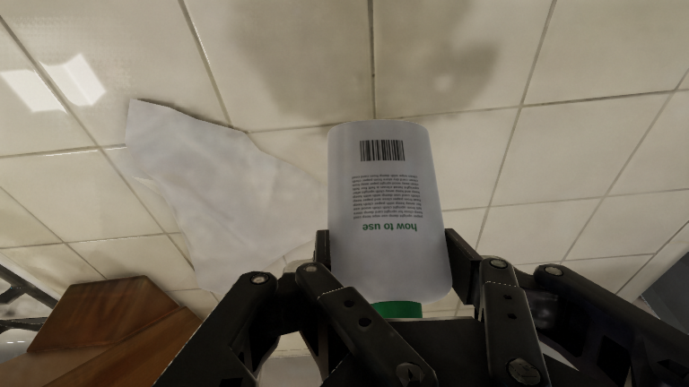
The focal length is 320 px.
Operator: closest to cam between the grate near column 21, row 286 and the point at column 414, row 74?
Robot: point at column 414, row 74
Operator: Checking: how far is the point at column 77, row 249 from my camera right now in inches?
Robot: 13.7
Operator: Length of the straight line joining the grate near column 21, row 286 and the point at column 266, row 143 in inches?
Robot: 16.3
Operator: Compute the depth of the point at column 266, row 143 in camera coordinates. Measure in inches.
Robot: 10.2
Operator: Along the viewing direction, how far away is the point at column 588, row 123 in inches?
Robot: 10.0
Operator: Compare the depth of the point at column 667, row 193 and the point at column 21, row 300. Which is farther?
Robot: point at column 21, row 300
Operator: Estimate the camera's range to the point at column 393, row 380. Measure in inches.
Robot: 2.7
